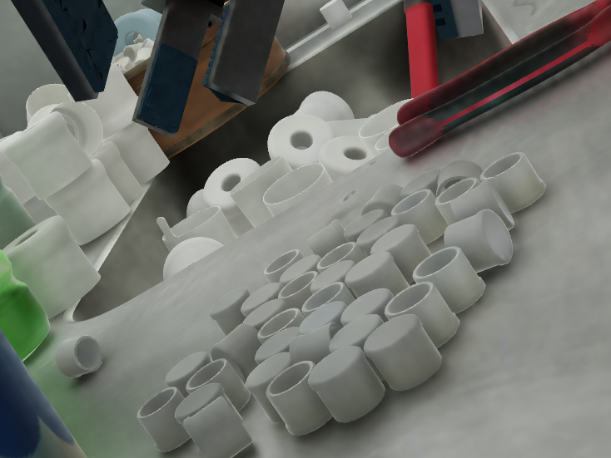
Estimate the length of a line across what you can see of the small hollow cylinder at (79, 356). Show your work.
Real size ~ 2.5 cm
Opposite edges: (55, 362), (102, 351)
Size in the image = sqrt((102 - 55)**2 + (362 - 351)**2) = 48 px
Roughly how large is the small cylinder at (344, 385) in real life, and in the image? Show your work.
Real size ~ 1.9 cm
Opposite edges: (322, 400), (371, 368)
Size in the image = sqrt((371 - 322)**2 + (400 - 368)**2) = 59 px
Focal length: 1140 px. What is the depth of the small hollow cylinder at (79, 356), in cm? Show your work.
Distance from the camera = focal length * real size / size in the image = 1140 * 2.5 / 48 = 59.4 cm
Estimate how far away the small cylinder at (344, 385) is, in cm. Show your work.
Distance from the camera = focal length * real size / size in the image = 1140 * 1.9 / 59 = 36.7 cm
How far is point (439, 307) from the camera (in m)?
0.378
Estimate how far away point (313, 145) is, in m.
0.959
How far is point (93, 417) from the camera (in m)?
0.530
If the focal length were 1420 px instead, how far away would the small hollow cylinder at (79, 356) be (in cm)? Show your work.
Distance from the camera = focal length * real size / size in the image = 1420 * 2.5 / 48 = 74.0 cm
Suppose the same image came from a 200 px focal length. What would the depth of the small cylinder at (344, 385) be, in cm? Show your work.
Distance from the camera = focal length * real size / size in the image = 200 * 1.9 / 59 = 6.4 cm
